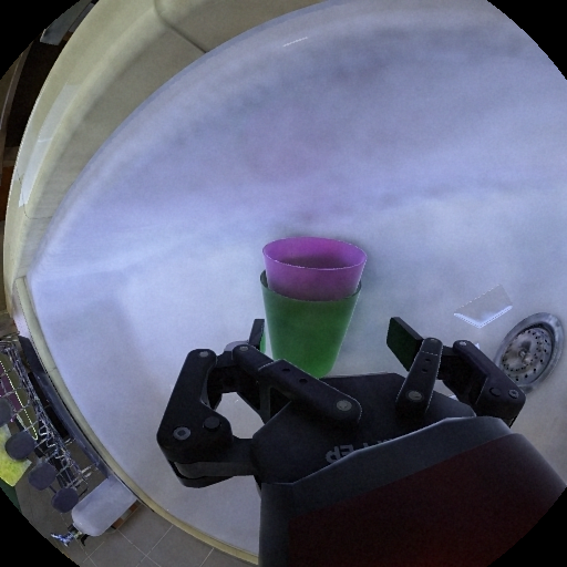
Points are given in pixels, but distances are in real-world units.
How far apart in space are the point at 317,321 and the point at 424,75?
0.144m

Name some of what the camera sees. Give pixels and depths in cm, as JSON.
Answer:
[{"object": "sink drain strainer", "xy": [521, 354], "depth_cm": 17.1}, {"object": "pink cup", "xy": [312, 257], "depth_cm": 21.2}, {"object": "dish rack", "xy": [28, 346], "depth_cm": 21.2}, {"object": "white soap pump bottle", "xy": [113, 496], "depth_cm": 22.7}]

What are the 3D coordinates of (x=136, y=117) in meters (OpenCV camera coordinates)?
(-0.054, -0.061, 0.063)

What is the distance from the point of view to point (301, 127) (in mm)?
77

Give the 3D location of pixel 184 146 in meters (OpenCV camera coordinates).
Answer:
(-0.036, -0.050, 0.073)

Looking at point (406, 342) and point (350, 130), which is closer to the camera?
point (350, 130)

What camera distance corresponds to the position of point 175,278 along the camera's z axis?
28.4cm

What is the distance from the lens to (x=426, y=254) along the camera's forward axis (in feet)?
0.591

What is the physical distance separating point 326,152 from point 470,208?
149 mm

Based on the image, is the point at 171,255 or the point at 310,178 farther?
the point at 171,255

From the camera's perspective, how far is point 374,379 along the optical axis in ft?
0.289

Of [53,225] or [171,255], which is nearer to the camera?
[53,225]

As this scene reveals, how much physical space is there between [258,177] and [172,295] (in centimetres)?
23.1

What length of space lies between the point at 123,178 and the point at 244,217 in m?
0.126

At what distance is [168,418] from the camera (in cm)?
6.2

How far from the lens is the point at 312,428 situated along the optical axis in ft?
0.214

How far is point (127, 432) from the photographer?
29.0 cm

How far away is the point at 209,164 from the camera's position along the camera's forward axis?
9.3 cm
